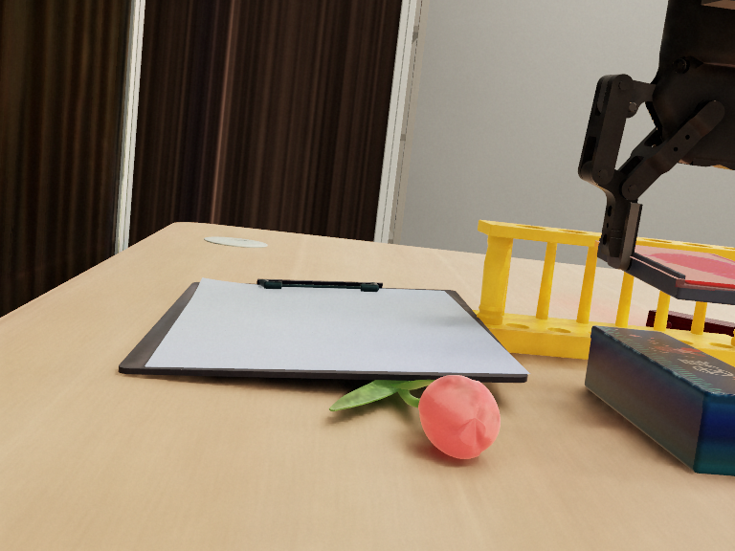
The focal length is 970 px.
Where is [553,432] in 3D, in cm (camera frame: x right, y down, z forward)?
(9.5, 8.1, 49.7)

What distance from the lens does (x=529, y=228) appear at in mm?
682

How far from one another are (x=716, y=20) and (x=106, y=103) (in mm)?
917

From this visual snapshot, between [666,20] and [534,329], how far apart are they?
0.250 metres

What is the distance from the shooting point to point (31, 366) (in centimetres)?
50.6

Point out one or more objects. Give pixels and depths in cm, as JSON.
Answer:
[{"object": "clipboard", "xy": [216, 336], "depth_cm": 59.7}, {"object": "pink tulip", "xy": [458, 413], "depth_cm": 41.8}, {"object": "dark blue box", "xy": [641, 368], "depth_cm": 52.2}]

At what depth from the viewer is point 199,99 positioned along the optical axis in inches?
79.58

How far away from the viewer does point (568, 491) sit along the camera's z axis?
0.410m

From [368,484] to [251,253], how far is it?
0.713 meters

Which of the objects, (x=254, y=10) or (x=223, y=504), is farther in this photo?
(x=254, y=10)

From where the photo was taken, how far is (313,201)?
2107 millimetres

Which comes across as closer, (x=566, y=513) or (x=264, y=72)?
(x=566, y=513)

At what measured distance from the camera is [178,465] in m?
0.386

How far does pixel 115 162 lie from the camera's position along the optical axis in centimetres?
127.8

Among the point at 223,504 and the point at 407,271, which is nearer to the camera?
the point at 223,504

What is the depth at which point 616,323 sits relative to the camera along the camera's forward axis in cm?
75.8

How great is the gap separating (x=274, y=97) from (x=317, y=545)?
1.798 m

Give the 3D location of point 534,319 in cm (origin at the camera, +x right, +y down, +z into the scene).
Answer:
(12.8, 3.4, 74.2)
